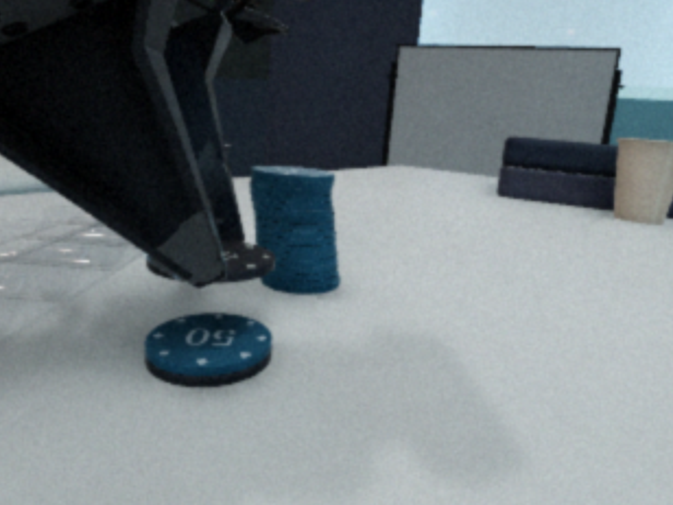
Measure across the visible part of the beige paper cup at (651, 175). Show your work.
Actual size ≈ 9.5 cm
Edge pixels: (648, 224), (654, 140)
Apparent size = √((654 − 648)² + (224 − 140)²) = 84 px
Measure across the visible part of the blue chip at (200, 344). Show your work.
Actual size ≈ 3.7 cm
Edge pixels: (144, 344), (270, 344)
Apparent size = 270 − 144 = 126 px
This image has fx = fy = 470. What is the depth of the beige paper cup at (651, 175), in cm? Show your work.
Depth = focal length × actual size ÷ apparent size = 470 × 9.5 ÷ 84 = 53.2 cm
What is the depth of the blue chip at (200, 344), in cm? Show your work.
Depth = focal length × actual size ÷ apparent size = 470 × 3.7 ÷ 126 = 13.8 cm
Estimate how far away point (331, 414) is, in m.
0.127
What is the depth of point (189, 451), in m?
0.108
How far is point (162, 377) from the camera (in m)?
0.134
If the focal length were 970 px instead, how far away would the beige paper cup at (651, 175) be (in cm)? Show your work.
Depth = focal length × actual size ÷ apparent size = 970 × 9.5 ÷ 84 = 109.7 cm
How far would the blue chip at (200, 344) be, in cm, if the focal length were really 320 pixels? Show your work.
Depth = focal length × actual size ÷ apparent size = 320 × 3.7 ÷ 126 = 9.4 cm
